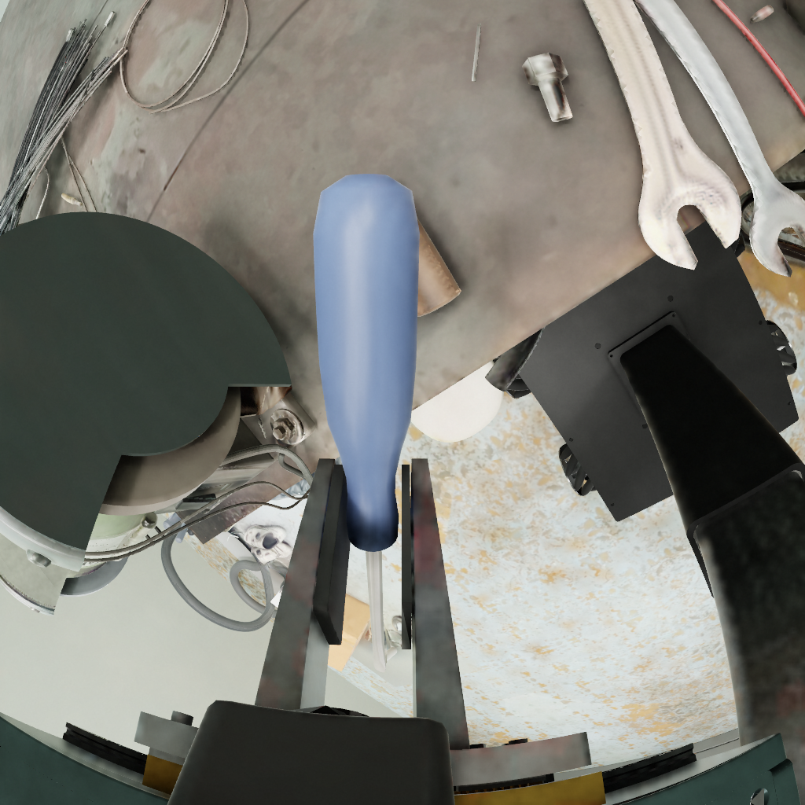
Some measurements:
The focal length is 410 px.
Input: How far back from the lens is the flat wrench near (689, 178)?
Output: 11.9 centimeters.
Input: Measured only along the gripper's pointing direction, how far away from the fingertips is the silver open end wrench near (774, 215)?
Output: 5.9 centimeters.
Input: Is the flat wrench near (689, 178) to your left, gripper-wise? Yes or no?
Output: No.
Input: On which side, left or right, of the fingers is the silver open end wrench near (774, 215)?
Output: Right.
